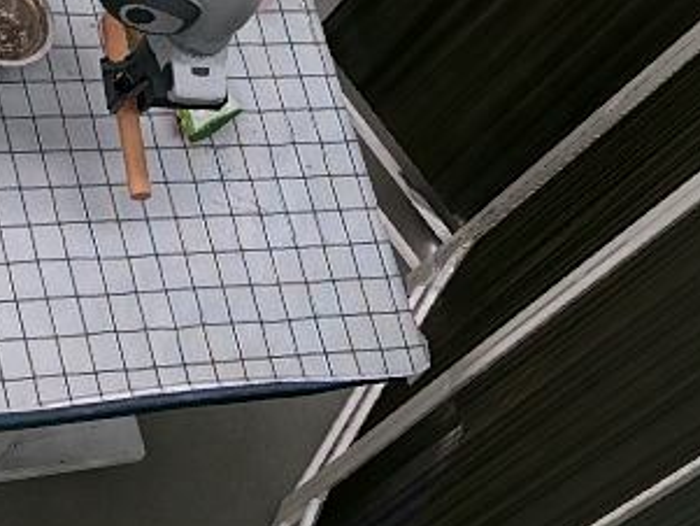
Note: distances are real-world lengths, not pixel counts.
Q: For the log: distance between the spot at pixel (347, 338) and the spot at pixel (273, 236)?
A: 0.16 m
Q: At what distance from the camera does the spot at pixel (347, 338) appear?
A: 3.09 m
Q: Can you tell how far the wooden stick located at (136, 192) is from the camera?
A: 2.93 m
